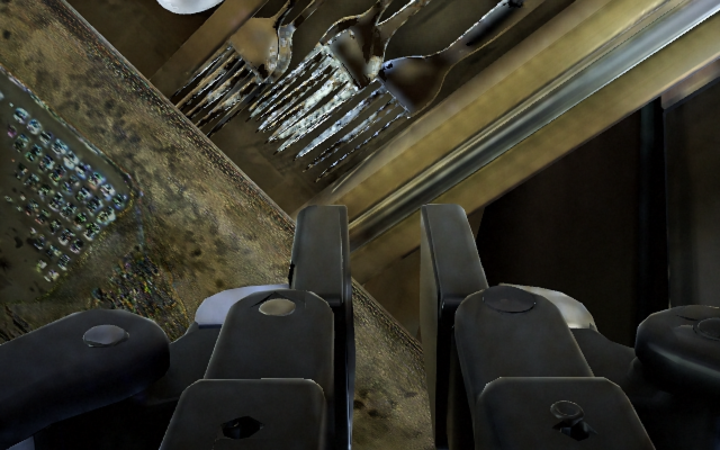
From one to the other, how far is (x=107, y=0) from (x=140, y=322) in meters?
0.318

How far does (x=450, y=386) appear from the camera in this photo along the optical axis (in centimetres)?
10.4

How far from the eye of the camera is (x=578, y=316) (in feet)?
0.350

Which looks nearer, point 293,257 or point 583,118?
point 293,257

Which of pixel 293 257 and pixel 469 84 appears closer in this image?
pixel 293 257

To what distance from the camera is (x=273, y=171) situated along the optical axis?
408 millimetres

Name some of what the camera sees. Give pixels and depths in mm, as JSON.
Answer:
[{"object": "table fork", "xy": [415, 91], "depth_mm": 360}, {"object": "silver fork", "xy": [362, 26], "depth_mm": 342}]

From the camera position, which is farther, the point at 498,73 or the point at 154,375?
the point at 498,73

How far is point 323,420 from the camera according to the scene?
2.75 inches

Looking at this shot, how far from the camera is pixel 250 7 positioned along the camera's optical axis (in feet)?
1.081

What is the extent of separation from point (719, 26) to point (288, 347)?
253 mm

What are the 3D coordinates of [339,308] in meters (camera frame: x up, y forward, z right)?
(-0.010, 0.104, -0.003)

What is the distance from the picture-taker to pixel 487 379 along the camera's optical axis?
0.080 m

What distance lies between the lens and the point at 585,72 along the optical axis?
12.14 inches

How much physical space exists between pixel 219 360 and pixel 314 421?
19 millimetres

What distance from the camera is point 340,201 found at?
0.371 meters

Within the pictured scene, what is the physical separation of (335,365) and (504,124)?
0.239m

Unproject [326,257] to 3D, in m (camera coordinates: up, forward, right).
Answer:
(-0.004, 0.116, -0.004)
